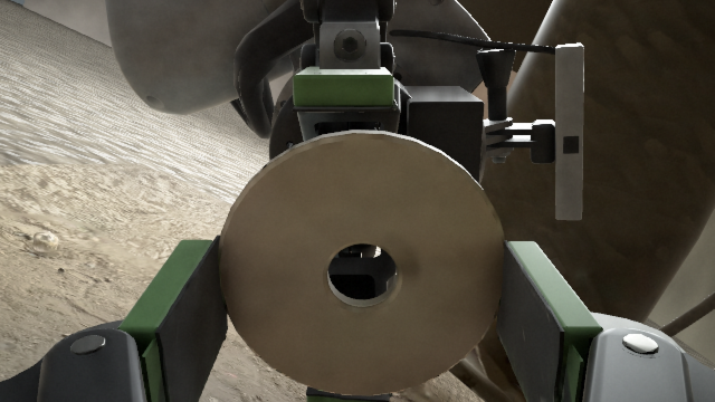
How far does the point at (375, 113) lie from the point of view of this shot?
183 millimetres

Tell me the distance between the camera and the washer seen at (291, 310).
119 millimetres

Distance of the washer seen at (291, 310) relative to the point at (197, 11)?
264 millimetres

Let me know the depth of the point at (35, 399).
74 millimetres

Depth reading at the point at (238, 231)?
113 millimetres

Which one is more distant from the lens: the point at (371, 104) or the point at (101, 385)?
the point at (371, 104)

